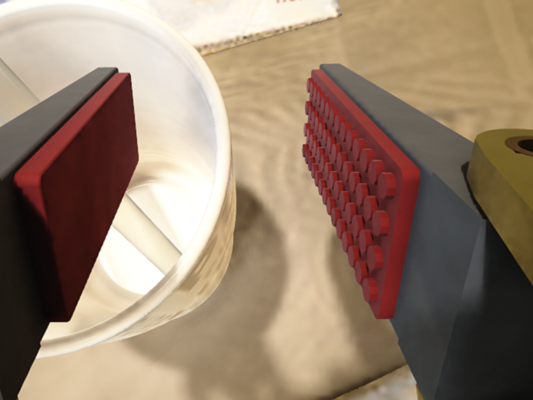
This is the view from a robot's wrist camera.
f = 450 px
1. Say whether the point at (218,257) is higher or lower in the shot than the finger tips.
The point at (218,257) is lower in the shot.
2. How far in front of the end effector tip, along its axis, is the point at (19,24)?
Close to 2.9 cm.
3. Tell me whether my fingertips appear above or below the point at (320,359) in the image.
In the image, the fingertips are above the point at (320,359).
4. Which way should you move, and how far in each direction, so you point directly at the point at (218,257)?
Move 0.0 cm left and 4.4 cm down to align with the point at (218,257).
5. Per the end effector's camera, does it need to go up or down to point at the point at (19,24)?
It has to go up to point at the point at (19,24).
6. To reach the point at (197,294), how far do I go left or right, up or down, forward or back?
0.6 cm left, 5.8 cm down and 0.9 cm forward to get there.
